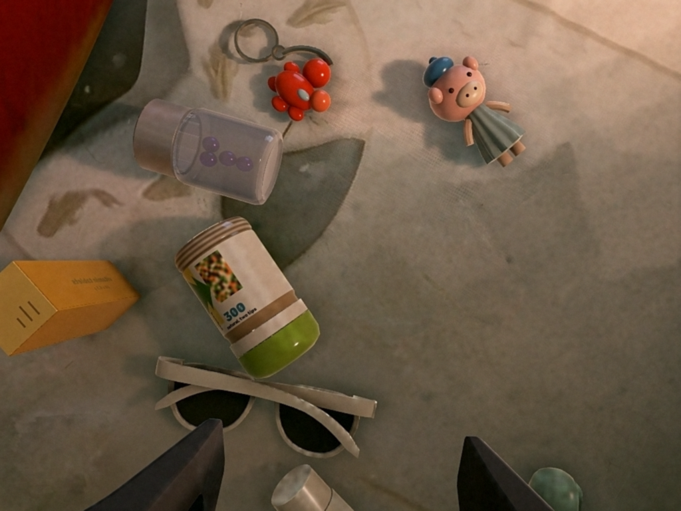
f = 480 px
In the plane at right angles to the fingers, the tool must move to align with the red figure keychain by 0.038 m to the left and 0.062 m up.
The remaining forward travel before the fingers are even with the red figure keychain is 0.193 m.
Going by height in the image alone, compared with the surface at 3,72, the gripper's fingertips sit lower.
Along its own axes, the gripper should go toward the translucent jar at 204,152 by 0.074 m to the left and 0.034 m up.
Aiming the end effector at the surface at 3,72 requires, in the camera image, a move up.
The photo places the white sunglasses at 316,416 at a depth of 0.249 m.
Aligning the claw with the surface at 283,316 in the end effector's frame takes 0.034 m to the left and 0.039 m down.
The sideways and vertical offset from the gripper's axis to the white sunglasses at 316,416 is 0.018 m to the left and 0.093 m down.
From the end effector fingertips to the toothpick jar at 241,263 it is 0.143 m.
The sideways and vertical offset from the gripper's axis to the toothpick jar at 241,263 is 0.054 m to the left and 0.015 m down.
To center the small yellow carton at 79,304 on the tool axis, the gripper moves 0.122 m to the left and 0.024 m down.
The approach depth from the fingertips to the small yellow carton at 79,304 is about 0.104 m.
